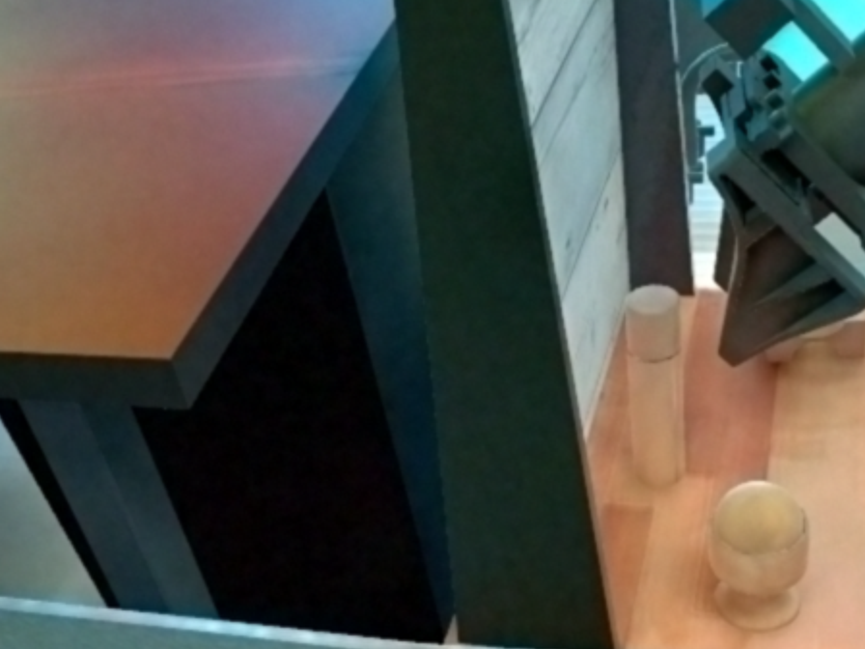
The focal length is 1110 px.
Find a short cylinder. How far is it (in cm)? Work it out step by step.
Position in the image: (645, 308)
Endpoints: (653, 285), (653, 358)
Size in the image = 358 - 285 = 73 px
True size ~ 3.9 cm
Distance = focal length * true size / size in the image = 1110 * 3.9 / 73 = 59.3 cm
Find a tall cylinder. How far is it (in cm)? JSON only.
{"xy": [647, 389], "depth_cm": 60.7}
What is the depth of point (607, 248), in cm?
71.7
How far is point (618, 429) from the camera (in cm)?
69.8
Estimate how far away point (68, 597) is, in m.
1.455
